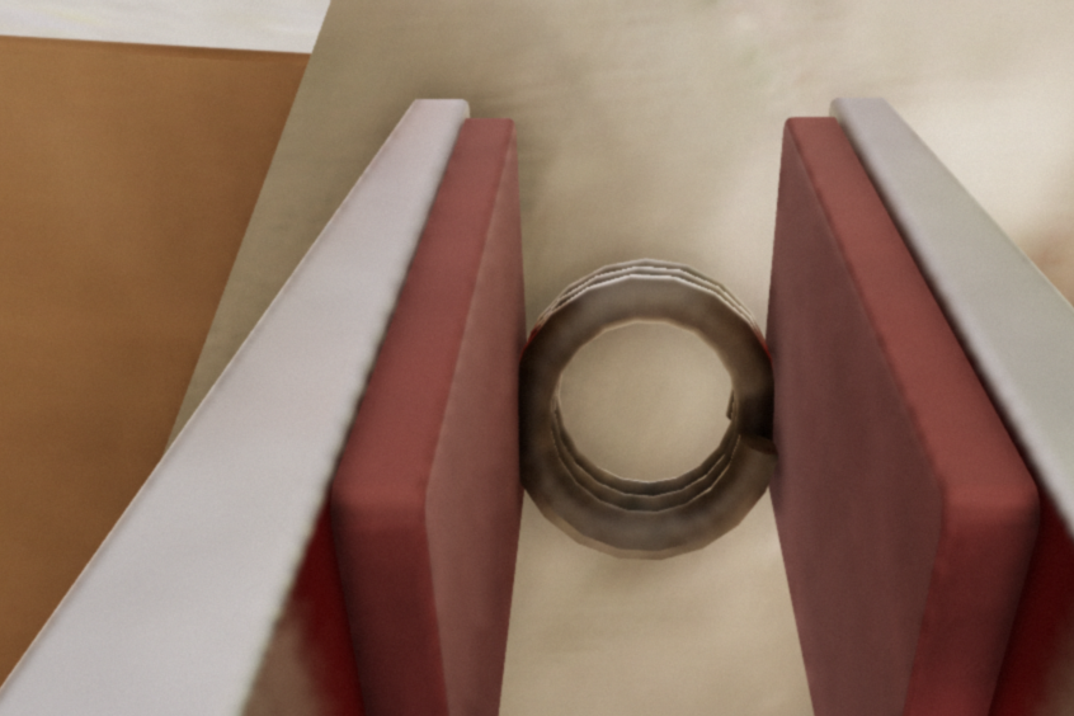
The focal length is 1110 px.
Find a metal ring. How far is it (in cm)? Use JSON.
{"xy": [573, 490], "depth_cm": 7.2}
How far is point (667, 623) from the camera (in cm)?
11.2
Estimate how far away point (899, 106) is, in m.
0.103
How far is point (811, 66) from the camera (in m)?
0.102
